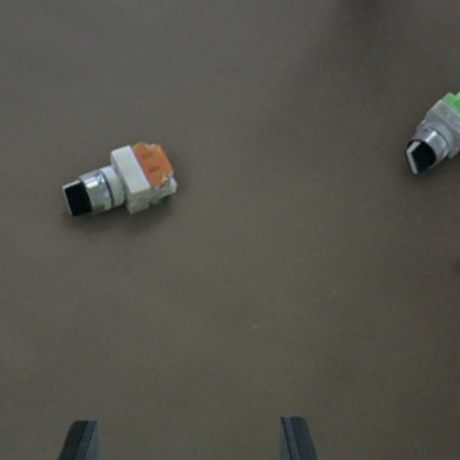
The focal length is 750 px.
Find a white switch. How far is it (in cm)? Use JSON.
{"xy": [447, 139], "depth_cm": 57.7}
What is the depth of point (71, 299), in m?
0.498
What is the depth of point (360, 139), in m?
0.598
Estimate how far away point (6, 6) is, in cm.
59.6
